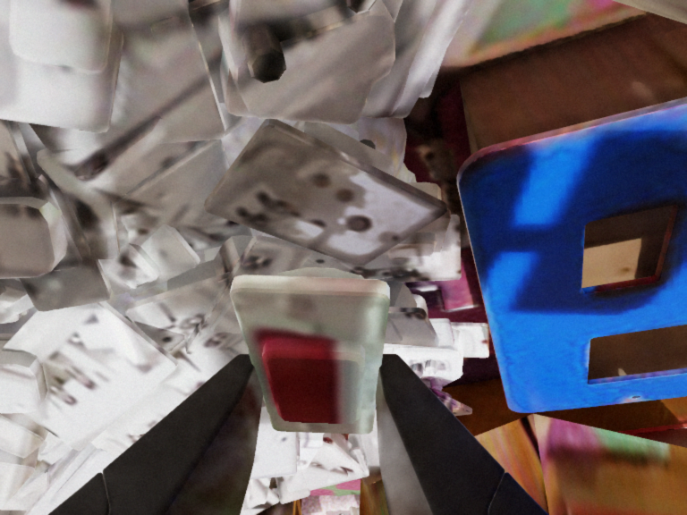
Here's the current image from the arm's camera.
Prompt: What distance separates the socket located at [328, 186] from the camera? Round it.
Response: 0.13m.

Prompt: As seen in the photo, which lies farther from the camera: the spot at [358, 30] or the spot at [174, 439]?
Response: The spot at [358, 30].

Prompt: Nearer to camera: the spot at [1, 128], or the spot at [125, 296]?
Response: The spot at [1, 128].

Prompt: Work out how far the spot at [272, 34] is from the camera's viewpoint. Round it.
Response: 0.09m.

